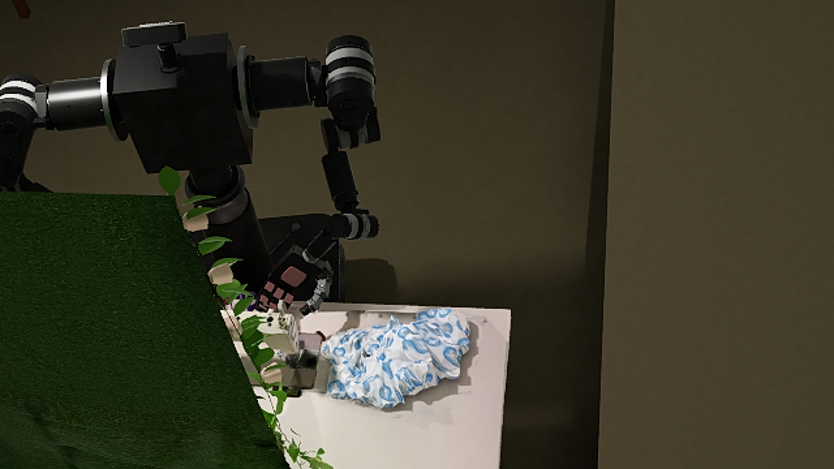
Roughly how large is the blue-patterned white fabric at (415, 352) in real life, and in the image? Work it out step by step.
Real size ≈ 41.7 cm
Edges: (328, 381), (467, 336)
Size in pixels = √((467 − 328)² + (381 − 336)²) = 146 px
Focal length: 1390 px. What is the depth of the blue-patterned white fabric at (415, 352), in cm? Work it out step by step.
Depth = focal length × real size / size in pixels = 1390 × 41.7 / 146 = 397.0 cm
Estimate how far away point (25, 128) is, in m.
3.628
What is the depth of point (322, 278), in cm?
399.2
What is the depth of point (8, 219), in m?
2.677
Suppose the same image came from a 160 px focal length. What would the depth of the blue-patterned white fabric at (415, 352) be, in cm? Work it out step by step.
Depth = focal length × real size / size in pixels = 160 × 41.7 / 146 = 45.7 cm
